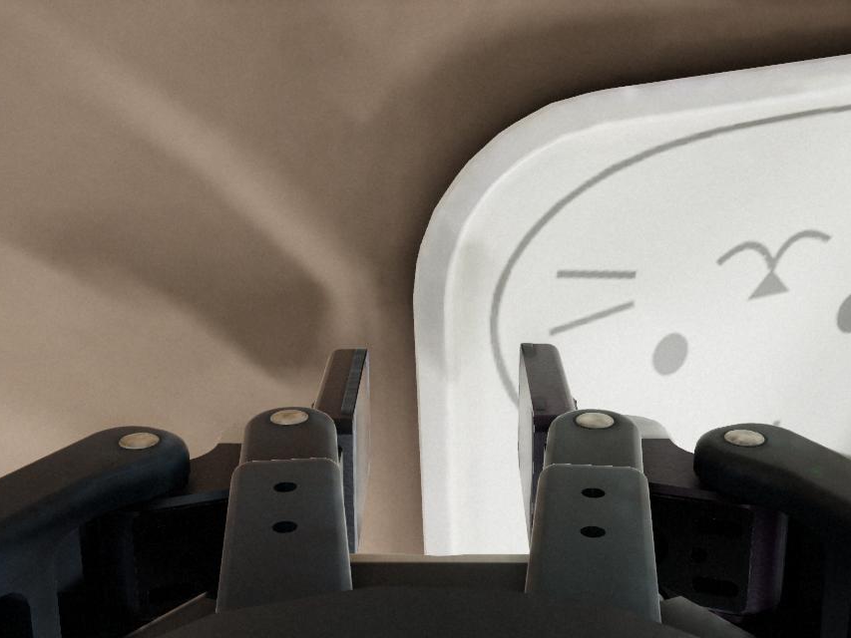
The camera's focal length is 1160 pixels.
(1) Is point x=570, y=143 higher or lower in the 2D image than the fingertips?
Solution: In the 2D image, point x=570, y=143 appears higher than the fingertips.
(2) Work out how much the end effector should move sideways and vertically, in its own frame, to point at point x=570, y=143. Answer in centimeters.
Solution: Move 2.1 centimeters right and 4.3 centimeters up.
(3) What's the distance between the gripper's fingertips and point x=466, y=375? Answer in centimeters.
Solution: The gap is 1.2 centimeters.
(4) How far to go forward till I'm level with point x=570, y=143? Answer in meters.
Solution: 0.006 meters forward.
